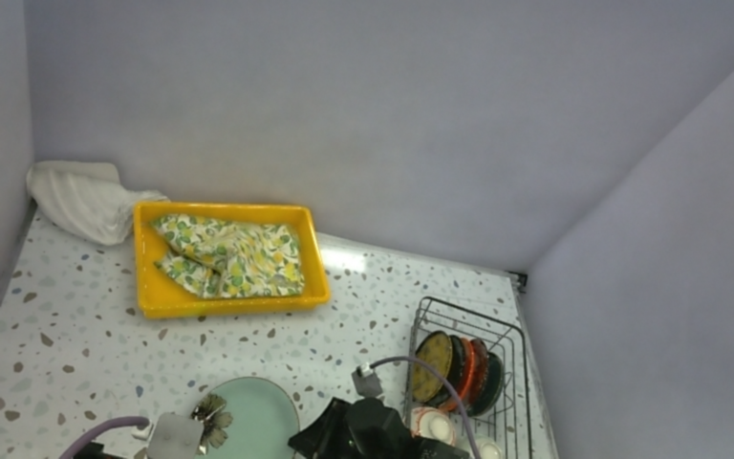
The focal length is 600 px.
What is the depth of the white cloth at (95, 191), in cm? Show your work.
True size ~ 15.4 cm
Edge pixels: (71, 233), (112, 164)
Apparent size = sqrt((112 - 71)**2 + (233 - 164)**2) = 80 px
Distance = focal length * true size / apparent size = 600 * 15.4 / 80 = 115.5 cm
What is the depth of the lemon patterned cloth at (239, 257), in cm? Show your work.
True size ~ 28.2 cm
Edge pixels: (164, 257), (301, 257)
Apparent size = 301 - 164 = 137 px
Distance = focal length * true size / apparent size = 600 * 28.2 / 137 = 123.5 cm
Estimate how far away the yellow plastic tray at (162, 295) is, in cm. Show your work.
True size ~ 37.5 cm
Edge pixels: (135, 260), (319, 251)
Apparent size = sqrt((319 - 135)**2 + (260 - 251)**2) = 184 px
Distance = focal length * true size / apparent size = 600 * 37.5 / 184 = 122.3 cm
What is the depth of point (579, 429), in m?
1.30
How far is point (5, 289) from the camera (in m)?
1.08
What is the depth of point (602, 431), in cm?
123.6
